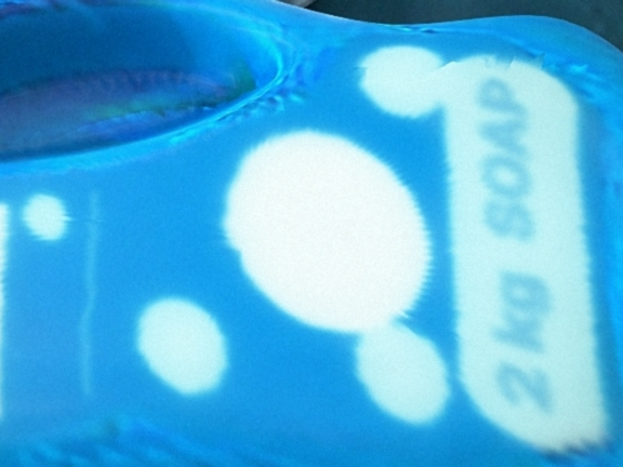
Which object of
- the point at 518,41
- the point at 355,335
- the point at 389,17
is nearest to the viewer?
the point at 355,335

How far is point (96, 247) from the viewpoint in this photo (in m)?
0.408

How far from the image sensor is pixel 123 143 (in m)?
0.434

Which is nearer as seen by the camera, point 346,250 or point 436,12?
point 346,250

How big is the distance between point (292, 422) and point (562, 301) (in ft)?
0.206

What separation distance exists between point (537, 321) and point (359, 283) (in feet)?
0.126

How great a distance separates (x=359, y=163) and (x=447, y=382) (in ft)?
0.171

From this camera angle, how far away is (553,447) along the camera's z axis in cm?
39.7

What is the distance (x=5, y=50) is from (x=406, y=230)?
105 millimetres

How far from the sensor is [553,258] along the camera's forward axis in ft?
1.334

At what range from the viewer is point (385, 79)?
0.423 metres

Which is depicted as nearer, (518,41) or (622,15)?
(518,41)

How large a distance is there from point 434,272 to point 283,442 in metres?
0.048

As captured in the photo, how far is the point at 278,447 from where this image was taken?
399mm

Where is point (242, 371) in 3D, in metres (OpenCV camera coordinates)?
(-0.014, 0.029, 0.400)

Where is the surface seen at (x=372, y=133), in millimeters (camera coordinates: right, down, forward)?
(13, -22, 417)

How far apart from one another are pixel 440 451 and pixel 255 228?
0.062 meters

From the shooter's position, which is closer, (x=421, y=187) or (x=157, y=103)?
(x=421, y=187)

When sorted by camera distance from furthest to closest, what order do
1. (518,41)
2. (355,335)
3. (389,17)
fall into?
(389,17)
(518,41)
(355,335)

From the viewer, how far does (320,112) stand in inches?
16.50

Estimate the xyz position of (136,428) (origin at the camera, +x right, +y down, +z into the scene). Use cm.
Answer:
(-3.7, 4.1, 39.9)

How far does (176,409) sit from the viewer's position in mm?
399

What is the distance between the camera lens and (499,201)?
0.411 metres
